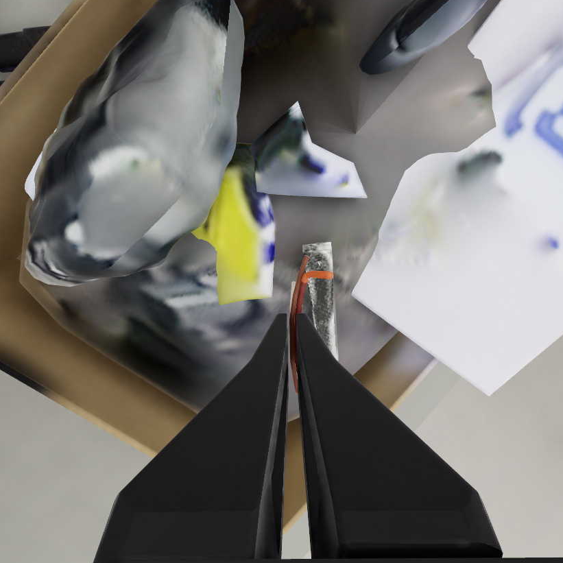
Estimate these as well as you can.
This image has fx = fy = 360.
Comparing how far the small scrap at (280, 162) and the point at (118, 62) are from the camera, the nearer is the point at (118, 62).
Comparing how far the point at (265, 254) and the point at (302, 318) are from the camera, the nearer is the point at (302, 318).
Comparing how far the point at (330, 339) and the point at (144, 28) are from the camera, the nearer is the point at (144, 28).
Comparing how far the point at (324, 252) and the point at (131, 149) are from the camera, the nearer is the point at (131, 149).
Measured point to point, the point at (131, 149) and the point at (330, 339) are 10.1 centimetres apart.
